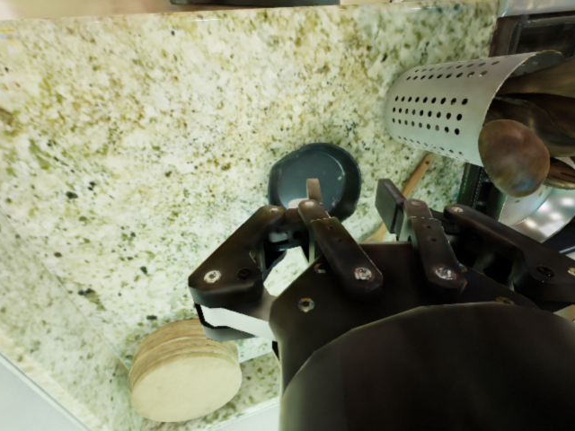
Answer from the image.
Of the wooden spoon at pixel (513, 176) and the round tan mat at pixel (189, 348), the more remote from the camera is the round tan mat.
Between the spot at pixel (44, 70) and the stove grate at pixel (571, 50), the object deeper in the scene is the stove grate at pixel (571, 50).
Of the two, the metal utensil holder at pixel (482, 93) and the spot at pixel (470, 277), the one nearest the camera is the spot at pixel (470, 277).
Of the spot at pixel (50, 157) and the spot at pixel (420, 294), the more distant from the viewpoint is the spot at pixel (50, 157).
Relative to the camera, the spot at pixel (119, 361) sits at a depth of 48.4 cm.
